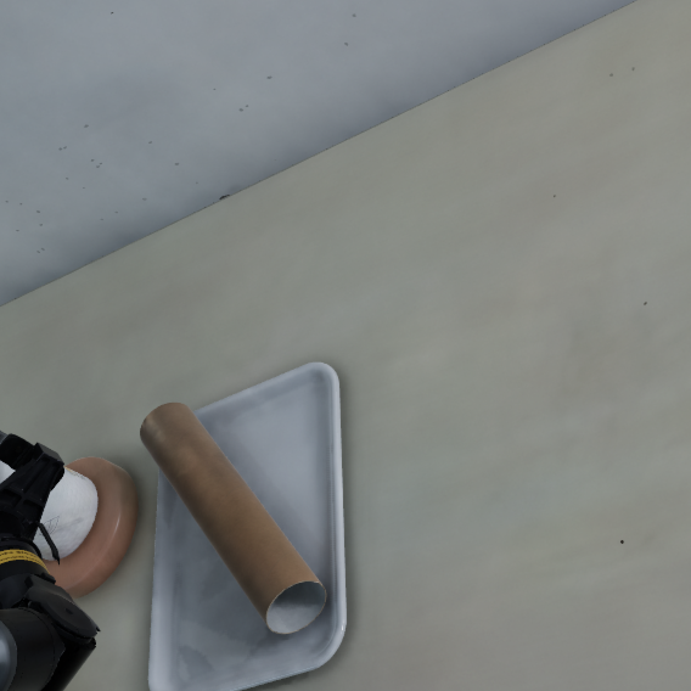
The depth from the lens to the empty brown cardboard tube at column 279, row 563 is 976 millimeters.
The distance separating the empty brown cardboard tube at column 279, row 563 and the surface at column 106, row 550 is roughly 236 millimeters.
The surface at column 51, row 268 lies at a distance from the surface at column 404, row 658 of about 658 millimeters.
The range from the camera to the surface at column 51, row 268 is 1406 millimeters.
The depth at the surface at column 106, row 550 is 1150 millimeters.
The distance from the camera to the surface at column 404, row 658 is 939 millimeters.
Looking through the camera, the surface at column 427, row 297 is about 1078 millimeters away.
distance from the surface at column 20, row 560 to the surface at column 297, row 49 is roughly 486 millimeters
